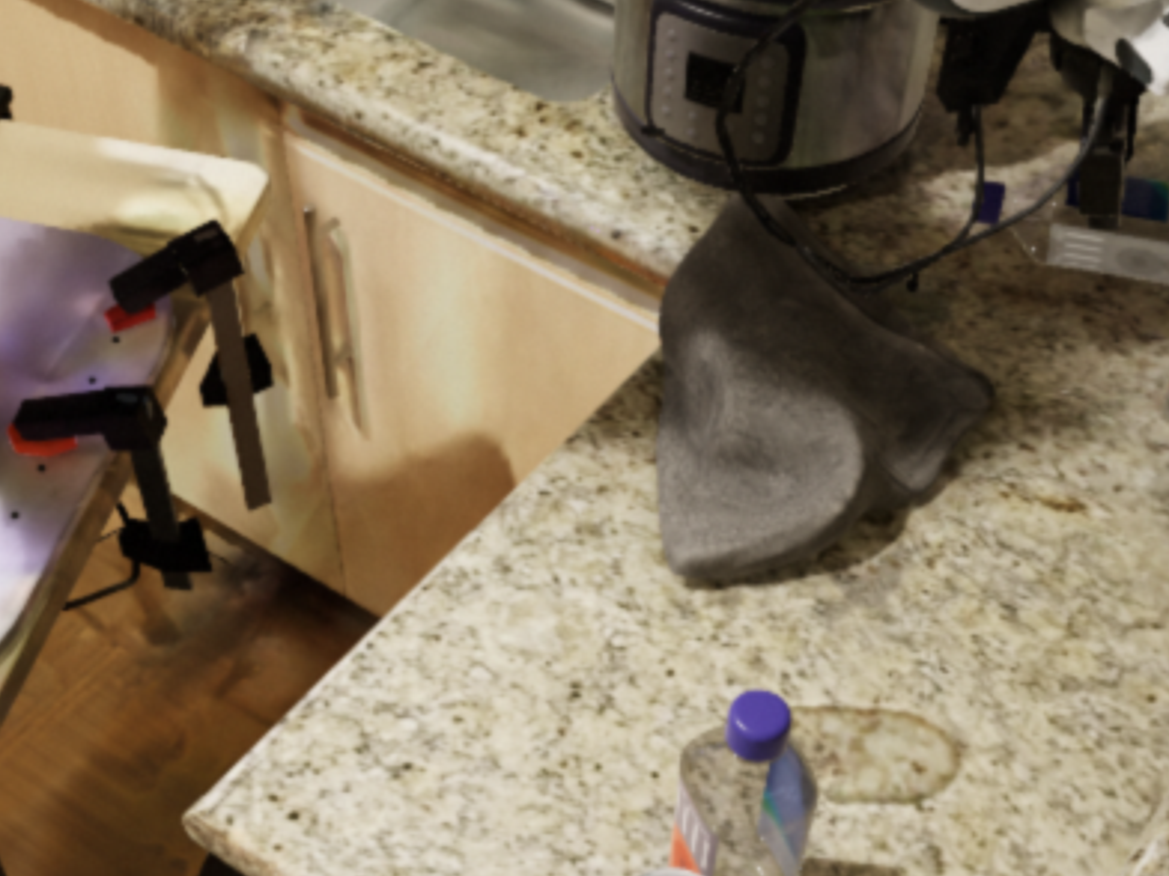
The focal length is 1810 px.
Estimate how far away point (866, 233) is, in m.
1.349
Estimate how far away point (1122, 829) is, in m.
1.042
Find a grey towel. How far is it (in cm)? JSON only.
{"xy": [764, 439], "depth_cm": 114.1}
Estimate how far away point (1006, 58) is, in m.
1.115
